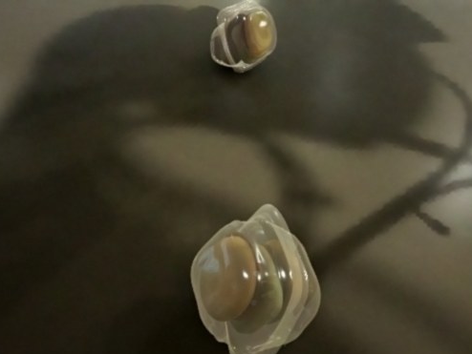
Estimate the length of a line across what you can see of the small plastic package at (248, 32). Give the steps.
Real size ≈ 4.2 cm
Edge pixels: (211, 51), (274, 20)
Size in pixels = √((274 − 211)² + (51 − 20)²) = 70 px
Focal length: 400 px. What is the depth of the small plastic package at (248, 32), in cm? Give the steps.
Distance from the camera = focal length × real size / size in pixels = 400 × 4.2 / 70 = 24.0 cm
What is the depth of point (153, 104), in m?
0.211
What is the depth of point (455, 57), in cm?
28.5
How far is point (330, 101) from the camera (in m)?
0.228
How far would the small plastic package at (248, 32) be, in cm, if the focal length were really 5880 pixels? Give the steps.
Distance from the camera = focal length × real size / size in pixels = 5880 × 4.2 / 70 = 352.8 cm
